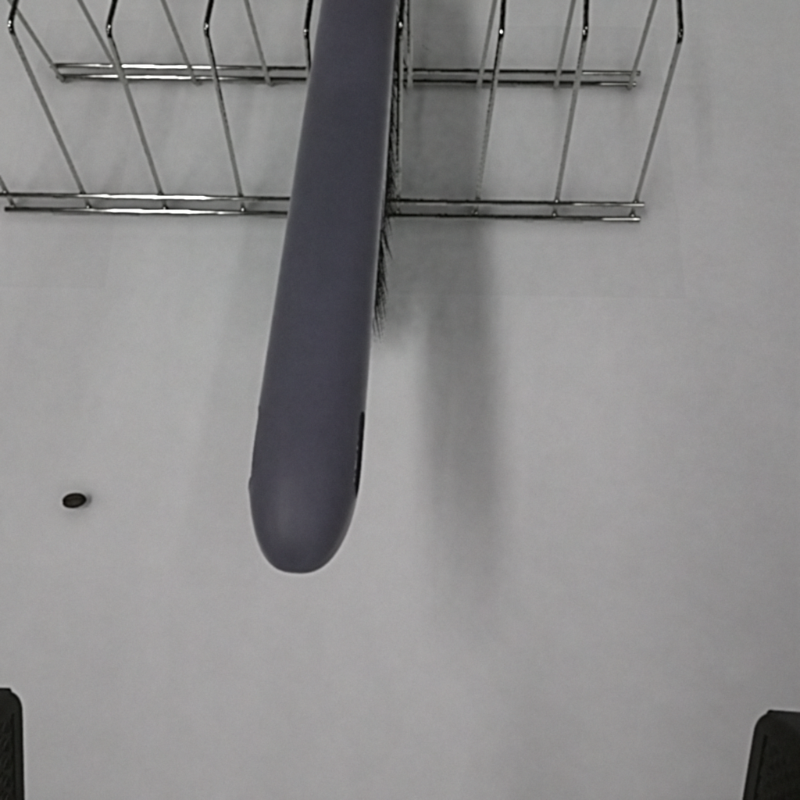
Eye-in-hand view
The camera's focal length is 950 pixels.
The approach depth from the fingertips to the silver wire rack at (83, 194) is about 351 millimeters.
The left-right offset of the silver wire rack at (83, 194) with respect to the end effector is 150 millimeters to the left.
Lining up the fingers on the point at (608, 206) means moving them 96 millimeters to the right and 51 millimeters up.
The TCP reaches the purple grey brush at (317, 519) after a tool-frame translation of 19 millimeters to the left, 12 millimeters down and 113 millimeters forward.
